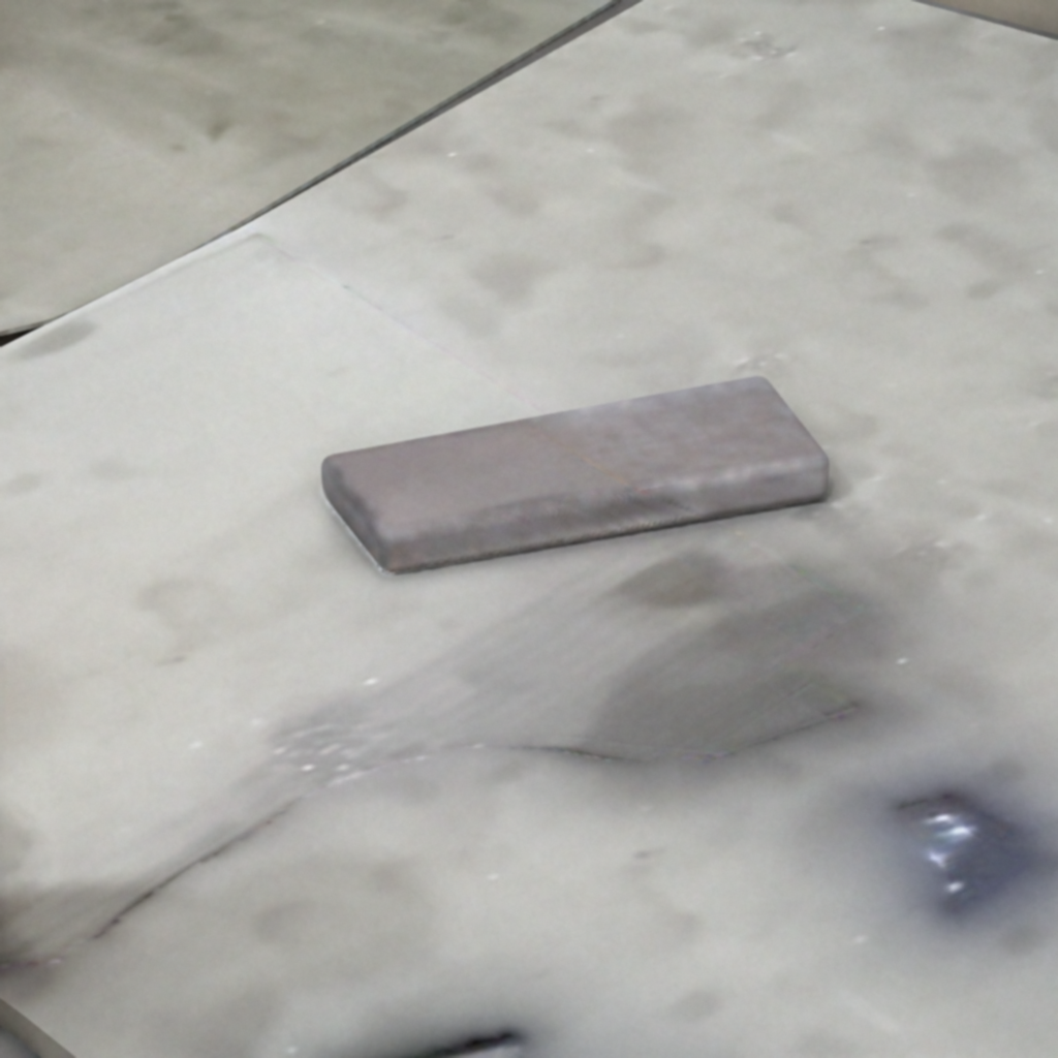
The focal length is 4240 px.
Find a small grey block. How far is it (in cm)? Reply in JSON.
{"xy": [555, 474], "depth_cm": 145.5}
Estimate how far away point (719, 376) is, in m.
1.554
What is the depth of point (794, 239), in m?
1.652
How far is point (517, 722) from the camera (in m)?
1.353
